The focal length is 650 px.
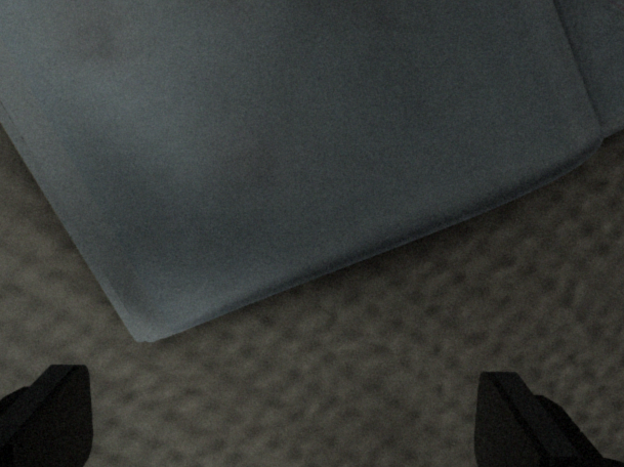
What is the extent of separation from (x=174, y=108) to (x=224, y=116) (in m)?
0.013

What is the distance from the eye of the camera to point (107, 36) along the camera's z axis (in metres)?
0.162

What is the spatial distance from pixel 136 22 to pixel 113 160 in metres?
0.036

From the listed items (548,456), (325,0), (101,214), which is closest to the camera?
(548,456)

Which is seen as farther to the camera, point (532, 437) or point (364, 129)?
point (364, 129)

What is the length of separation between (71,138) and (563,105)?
12.6 cm

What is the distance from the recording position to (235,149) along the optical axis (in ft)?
0.549

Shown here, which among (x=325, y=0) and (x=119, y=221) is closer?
(x=325, y=0)

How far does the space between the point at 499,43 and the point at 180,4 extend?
0.251 ft

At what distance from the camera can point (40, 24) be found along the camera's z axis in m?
0.162

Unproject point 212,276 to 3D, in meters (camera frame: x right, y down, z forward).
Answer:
(-0.028, 0.012, 0.179)

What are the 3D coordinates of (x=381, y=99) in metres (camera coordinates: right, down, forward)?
(0.017, -0.032, 0.159)

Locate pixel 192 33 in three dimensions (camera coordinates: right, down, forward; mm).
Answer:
(-29, -49, 160)

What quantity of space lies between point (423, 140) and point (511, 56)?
0.028 meters

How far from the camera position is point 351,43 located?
156 mm

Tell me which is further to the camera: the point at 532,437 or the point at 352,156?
the point at 352,156

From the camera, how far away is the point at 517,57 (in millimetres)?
157

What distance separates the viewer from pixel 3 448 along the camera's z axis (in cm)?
10.3

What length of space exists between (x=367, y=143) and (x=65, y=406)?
9.2 centimetres

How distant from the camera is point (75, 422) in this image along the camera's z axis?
5.21 inches

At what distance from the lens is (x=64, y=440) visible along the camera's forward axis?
0.413ft

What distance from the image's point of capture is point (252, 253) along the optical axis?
6.93 inches

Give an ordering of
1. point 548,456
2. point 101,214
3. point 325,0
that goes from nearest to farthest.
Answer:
point 548,456 < point 325,0 < point 101,214
